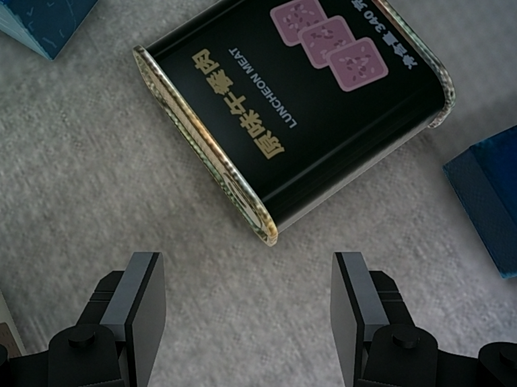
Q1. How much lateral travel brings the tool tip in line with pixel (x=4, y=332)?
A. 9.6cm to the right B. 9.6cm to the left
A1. B

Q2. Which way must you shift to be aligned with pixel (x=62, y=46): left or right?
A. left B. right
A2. A

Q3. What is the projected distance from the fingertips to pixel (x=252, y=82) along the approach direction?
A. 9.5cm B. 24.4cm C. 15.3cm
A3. A

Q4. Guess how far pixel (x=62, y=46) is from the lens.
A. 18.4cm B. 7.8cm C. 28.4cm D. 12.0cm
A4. C

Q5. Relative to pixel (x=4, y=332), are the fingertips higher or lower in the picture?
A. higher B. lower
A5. A

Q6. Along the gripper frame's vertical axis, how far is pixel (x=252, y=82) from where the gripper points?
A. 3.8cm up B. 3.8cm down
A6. A

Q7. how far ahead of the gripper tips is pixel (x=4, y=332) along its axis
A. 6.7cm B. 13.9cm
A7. A

